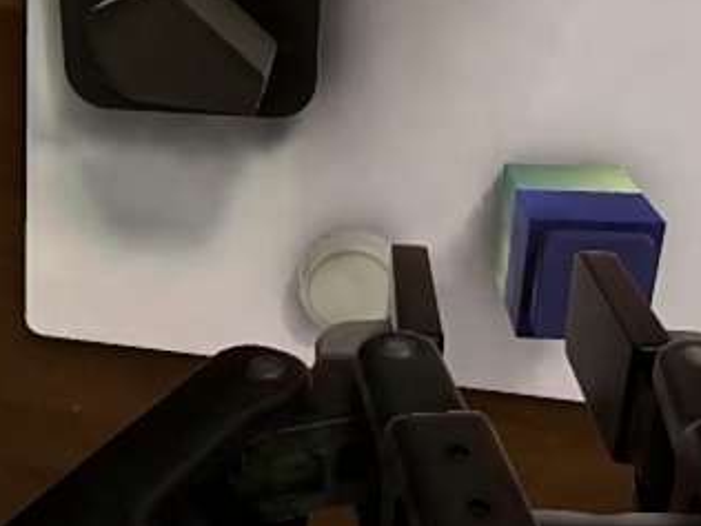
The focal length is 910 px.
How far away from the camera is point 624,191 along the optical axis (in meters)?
0.225

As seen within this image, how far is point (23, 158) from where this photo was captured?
0.250 meters

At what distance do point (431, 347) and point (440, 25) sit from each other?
0.125 meters

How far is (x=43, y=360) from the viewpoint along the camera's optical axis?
10.93 inches

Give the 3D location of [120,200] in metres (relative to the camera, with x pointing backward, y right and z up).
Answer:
(-0.247, -0.062, 0.017)

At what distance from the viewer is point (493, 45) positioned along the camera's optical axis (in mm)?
229

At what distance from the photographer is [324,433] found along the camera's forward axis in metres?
0.120

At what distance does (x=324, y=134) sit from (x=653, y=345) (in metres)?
0.125

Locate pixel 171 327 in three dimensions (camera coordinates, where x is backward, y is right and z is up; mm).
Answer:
(-264, -52, -18)

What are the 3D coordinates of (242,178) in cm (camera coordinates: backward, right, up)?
(-24.4, -2.9, 2.3)

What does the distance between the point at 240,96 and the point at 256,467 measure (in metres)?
0.089

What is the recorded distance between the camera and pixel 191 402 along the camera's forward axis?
0.365 feet

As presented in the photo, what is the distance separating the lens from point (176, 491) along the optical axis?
0.099 m

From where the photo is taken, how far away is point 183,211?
24.9 centimetres

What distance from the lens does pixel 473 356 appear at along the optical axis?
268 mm
